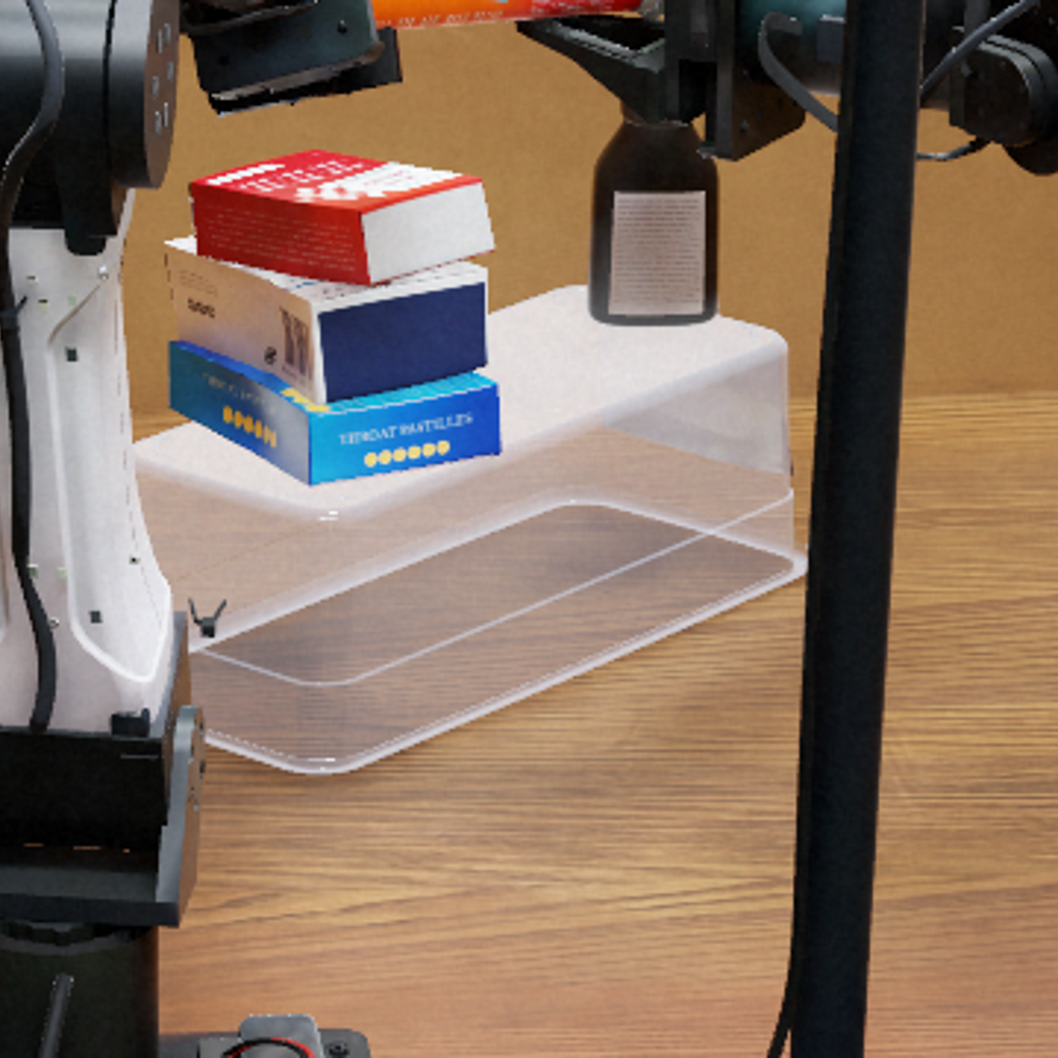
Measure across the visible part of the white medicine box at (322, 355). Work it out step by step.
Physical size ≈ 4.5 cm
Edge pixels: (318, 405), (329, 282)
Size in the image = √((329 - 318)² + (405 - 282)²) = 123 px
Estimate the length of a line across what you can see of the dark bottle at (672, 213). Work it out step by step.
Physical size ≈ 5.1 cm
Edge pixels: (591, 213), (720, 213)
Size in the image = 720 - 591 = 129 px
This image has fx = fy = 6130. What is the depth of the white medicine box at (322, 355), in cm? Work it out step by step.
Depth = focal length · physical size / size in the image = 6130 · 4.5 / 123 = 224.3 cm
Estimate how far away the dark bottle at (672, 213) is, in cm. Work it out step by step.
Depth = focal length · physical size / size in the image = 6130 · 5.1 / 129 = 242.3 cm
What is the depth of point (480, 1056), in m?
2.041
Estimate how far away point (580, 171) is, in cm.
264.4
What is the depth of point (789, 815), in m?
2.239
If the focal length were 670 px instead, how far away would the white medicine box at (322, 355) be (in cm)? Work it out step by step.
Depth = focal length · physical size / size in the image = 670 · 4.5 / 123 = 24.5 cm
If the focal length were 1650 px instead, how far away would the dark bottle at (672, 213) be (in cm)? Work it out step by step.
Depth = focal length · physical size / size in the image = 1650 · 5.1 / 129 = 65.2 cm
